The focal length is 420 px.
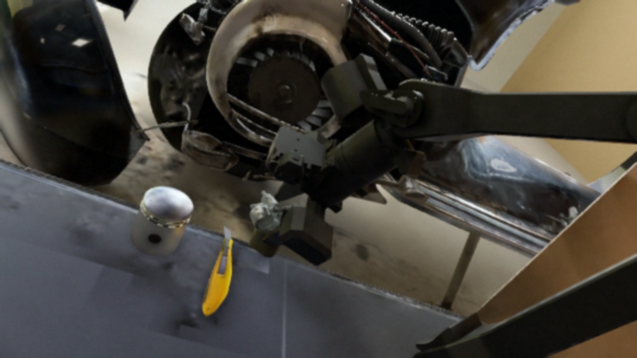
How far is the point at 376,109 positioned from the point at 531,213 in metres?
0.747

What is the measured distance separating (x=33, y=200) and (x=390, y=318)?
0.488m

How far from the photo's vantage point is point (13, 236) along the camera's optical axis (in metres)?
0.432

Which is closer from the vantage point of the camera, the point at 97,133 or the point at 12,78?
the point at 12,78

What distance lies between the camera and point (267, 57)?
0.651 m

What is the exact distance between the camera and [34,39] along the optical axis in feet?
1.838

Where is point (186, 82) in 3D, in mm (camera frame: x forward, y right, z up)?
(869, -276, 203)

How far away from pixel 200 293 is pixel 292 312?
0.119 metres

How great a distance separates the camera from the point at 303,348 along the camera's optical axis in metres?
0.496

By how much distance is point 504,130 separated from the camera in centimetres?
34.4

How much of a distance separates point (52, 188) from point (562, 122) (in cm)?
54.3

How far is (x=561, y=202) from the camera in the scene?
38.73 inches

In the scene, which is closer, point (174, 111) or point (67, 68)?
point (67, 68)

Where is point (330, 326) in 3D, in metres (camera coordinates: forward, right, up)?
(0.543, 0.016, -0.193)

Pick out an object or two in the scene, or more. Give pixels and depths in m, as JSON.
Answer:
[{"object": "yellow utility knife", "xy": [217, 277], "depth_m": 0.495}, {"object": "silver piston", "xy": [164, 212], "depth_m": 0.469}]

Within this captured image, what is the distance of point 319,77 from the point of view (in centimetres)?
65.8

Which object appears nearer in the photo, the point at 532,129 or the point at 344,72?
the point at 532,129

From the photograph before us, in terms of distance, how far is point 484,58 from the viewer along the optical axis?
765mm
